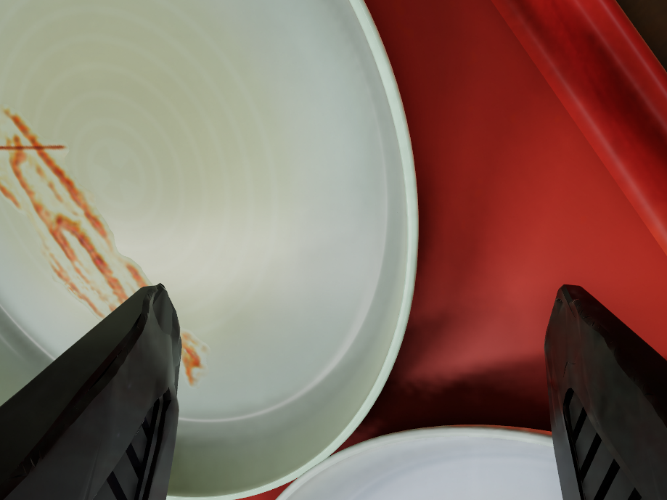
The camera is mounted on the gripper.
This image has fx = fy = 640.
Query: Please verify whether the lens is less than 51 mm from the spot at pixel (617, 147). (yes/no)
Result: no
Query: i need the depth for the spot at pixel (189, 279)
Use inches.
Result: Roughly 7.1 in.
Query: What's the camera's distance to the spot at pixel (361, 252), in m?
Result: About 0.153 m.
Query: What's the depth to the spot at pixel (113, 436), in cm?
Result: 7.4 cm from the camera.
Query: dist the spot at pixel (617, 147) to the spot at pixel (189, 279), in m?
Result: That's roughly 0.114 m.
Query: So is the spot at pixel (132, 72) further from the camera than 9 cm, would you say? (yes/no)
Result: yes
